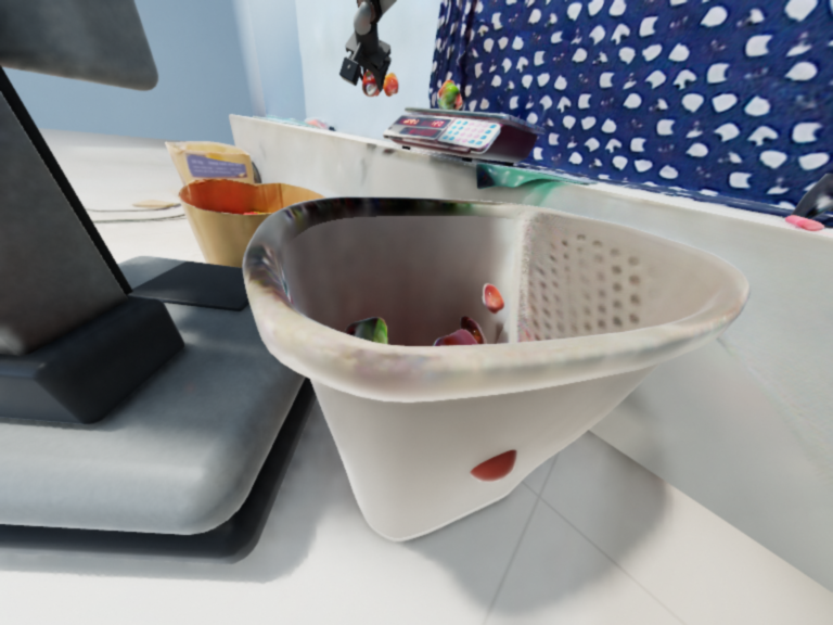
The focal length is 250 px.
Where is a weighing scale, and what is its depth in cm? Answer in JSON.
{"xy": [511, 122], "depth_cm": 57.0}
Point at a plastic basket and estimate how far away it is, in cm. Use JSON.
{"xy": [439, 404], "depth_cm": 13.6}
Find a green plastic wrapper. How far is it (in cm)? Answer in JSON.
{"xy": [485, 170], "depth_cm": 51.5}
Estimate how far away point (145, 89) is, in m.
0.275
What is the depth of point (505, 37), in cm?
76.2
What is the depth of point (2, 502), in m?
0.219
